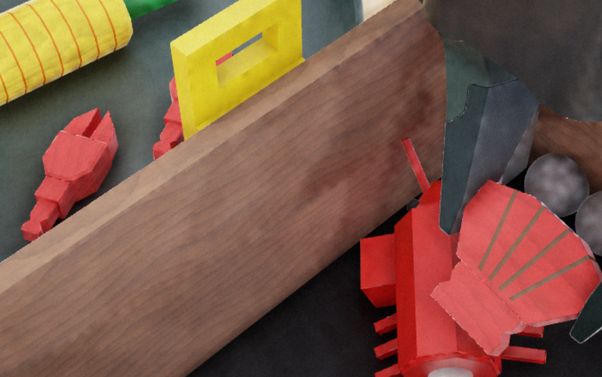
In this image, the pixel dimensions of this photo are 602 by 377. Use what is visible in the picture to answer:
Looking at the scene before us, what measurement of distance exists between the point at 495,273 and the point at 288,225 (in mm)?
80

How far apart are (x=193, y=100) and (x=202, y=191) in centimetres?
2.7

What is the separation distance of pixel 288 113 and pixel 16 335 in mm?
96

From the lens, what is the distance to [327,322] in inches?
15.29

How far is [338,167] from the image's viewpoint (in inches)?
14.30

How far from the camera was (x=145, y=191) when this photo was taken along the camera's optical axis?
11.73 inches

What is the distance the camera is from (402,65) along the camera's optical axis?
0.352m

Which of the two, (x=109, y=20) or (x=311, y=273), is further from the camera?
(x=109, y=20)

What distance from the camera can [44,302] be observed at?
29.4 centimetres

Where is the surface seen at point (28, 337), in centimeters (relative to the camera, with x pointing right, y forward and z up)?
(-7.1, 29.9, -3.9)

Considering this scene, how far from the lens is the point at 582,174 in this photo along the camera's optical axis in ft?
1.324

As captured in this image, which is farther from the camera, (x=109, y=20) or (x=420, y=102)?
(x=109, y=20)

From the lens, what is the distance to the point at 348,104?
34.3 cm

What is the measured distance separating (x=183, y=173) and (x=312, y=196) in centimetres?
6.9

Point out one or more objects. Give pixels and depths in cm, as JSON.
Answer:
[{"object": "corn cob", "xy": [24, 57], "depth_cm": 43.5}, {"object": "tail fin", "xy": [532, 269], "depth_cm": 30.5}]

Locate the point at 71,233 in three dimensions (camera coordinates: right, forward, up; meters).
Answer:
(-0.059, 0.290, -0.011)

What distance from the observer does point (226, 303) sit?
366mm
